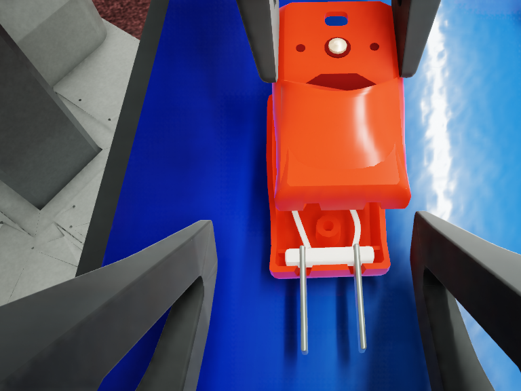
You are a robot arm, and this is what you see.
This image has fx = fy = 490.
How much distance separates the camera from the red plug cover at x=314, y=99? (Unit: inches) Approximately 4.0 inches.
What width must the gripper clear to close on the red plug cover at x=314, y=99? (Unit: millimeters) About 29 millimeters across.
